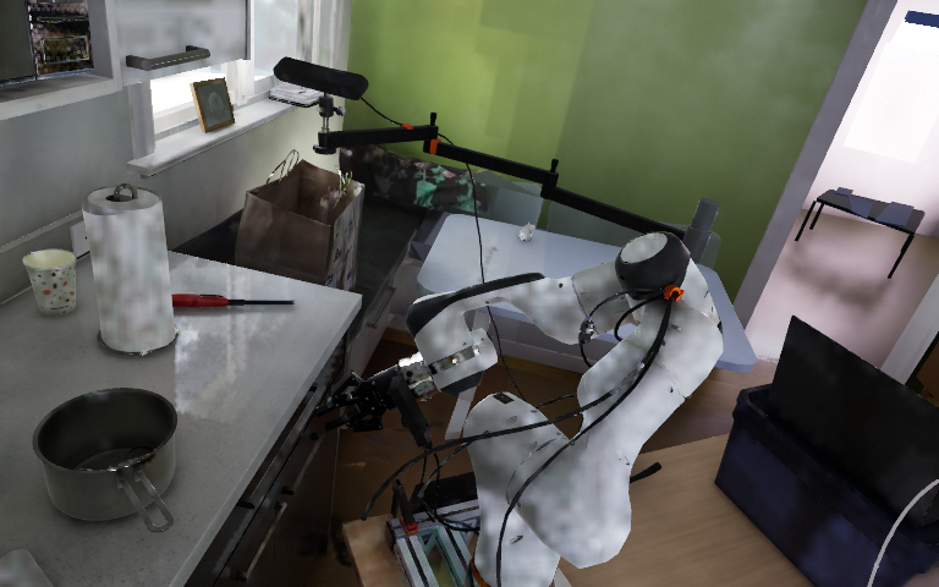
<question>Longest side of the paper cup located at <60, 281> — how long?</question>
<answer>Maybe 13.0 centimeters.</answer>
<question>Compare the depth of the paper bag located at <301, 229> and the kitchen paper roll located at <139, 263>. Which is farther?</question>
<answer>That would be the paper bag.</answer>
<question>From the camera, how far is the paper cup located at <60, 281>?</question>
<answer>Around 117.0 centimeters.</answer>
